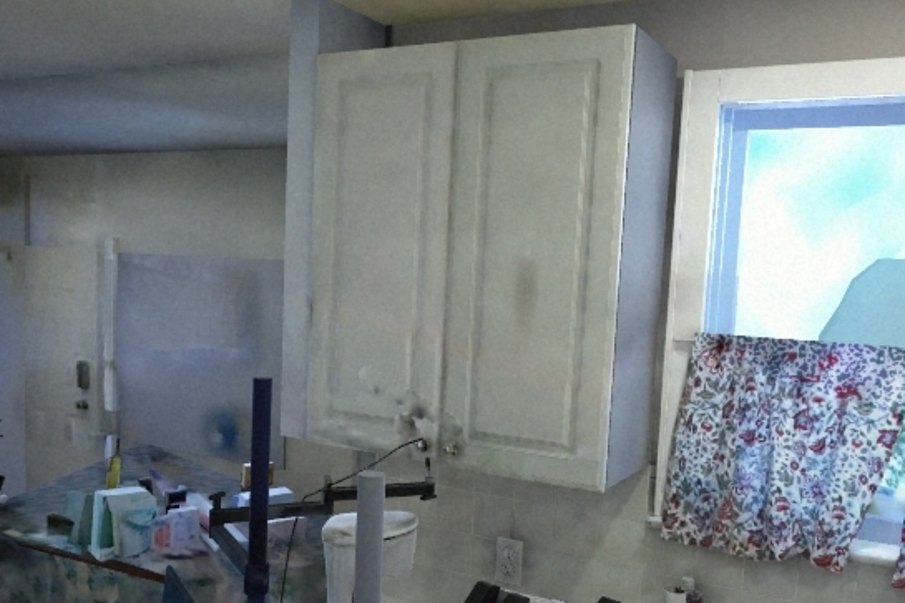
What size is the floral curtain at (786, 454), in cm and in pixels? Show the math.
True size ≈ 47.1 cm
Endpoints: (770, 559), (804, 340)
Size in the image = sqrt((804 - 770)^2 + (559 - 340)^2) = 222 px
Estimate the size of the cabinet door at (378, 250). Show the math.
True size ≈ 90.6 cm
Endpoints: (370, 451), (388, 48)
Size in the image = sqrt((388 - 370)^2 + (451 - 48)^2) = 403 px
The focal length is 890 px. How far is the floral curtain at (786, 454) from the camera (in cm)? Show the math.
Distance = focal length * true size / size in the image = 890 * 47.1 / 222 = 188.8 cm
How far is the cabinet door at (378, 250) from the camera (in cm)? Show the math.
Distance = focal length * true size / size in the image = 890 * 90.6 / 403 = 200.1 cm
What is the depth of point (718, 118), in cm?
192.2
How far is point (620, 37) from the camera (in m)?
1.705
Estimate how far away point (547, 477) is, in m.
1.848
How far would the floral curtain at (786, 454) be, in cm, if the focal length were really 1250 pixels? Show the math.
Distance = focal length * true size / size in the image = 1250 * 47.1 / 222 = 265.2 cm
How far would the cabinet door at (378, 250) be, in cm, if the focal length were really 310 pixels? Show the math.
Distance = focal length * true size / size in the image = 310 * 90.6 / 403 = 69.7 cm
